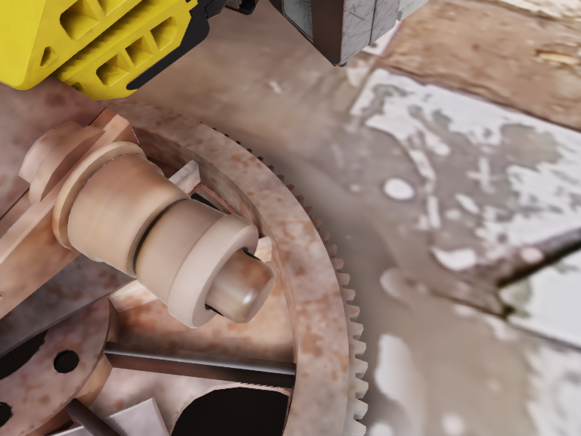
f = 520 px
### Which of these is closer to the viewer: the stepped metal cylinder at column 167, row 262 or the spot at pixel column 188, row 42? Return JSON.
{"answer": "stepped metal cylinder at column 167, row 262"}

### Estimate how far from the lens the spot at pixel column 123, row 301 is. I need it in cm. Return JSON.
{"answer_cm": 23.8}

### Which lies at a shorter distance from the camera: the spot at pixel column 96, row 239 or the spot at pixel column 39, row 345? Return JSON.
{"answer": "spot at pixel column 96, row 239"}

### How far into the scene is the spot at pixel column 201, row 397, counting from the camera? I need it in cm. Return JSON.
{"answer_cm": 24.5}

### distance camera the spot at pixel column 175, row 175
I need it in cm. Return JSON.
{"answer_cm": 28.0}

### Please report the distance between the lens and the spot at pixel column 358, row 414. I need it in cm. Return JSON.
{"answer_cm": 21.7}

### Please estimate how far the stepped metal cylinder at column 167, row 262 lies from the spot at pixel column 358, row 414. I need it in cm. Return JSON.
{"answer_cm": 12.3}

